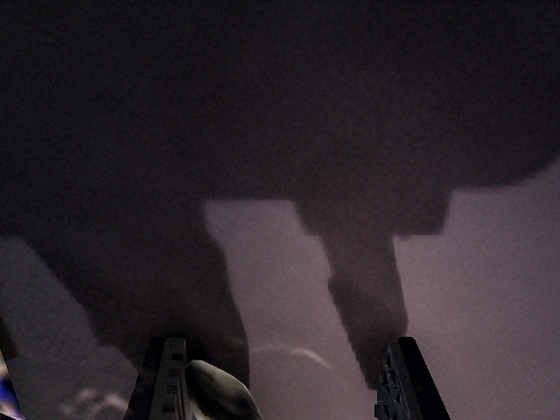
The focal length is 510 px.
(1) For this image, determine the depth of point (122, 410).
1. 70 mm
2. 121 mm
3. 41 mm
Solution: 2
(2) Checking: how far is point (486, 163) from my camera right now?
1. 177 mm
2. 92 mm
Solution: 2
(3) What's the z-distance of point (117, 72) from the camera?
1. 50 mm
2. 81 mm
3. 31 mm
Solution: 2
